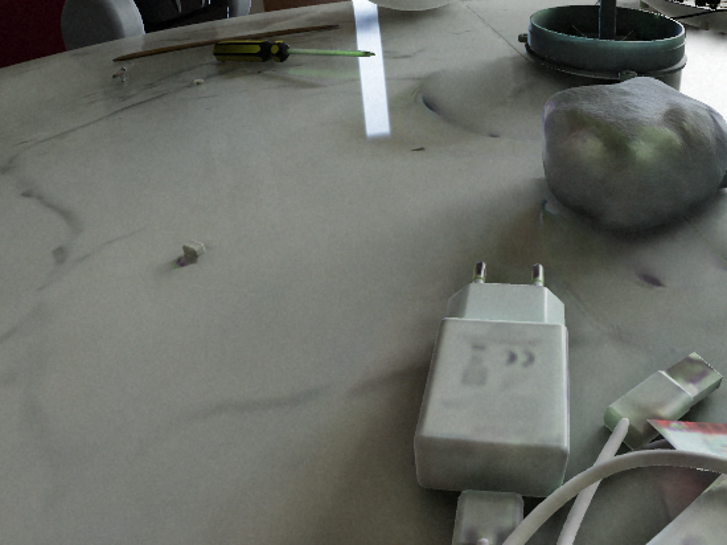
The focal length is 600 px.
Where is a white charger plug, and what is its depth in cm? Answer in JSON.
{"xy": [488, 418], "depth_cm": 12.5}
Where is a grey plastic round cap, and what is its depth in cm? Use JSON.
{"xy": [573, 44], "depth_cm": 34.1}
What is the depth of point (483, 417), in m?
0.126
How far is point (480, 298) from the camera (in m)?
0.165
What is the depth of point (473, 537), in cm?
10.8
